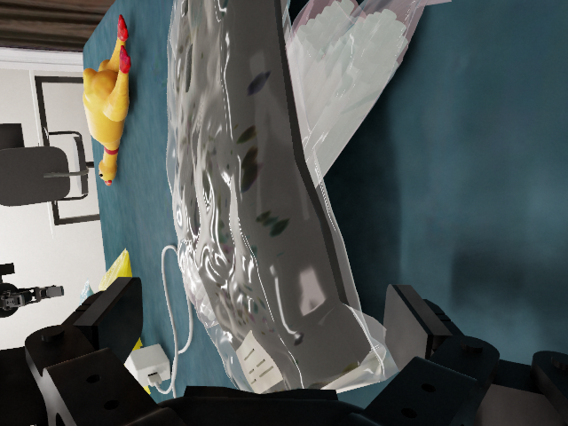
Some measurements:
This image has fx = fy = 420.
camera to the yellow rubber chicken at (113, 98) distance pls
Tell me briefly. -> 50.5 cm from the camera.
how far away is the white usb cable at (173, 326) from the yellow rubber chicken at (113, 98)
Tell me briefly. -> Best guess: 28.6 cm.
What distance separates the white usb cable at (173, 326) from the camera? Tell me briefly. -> The white usb cable at (173, 326) sits about 48.7 cm away.
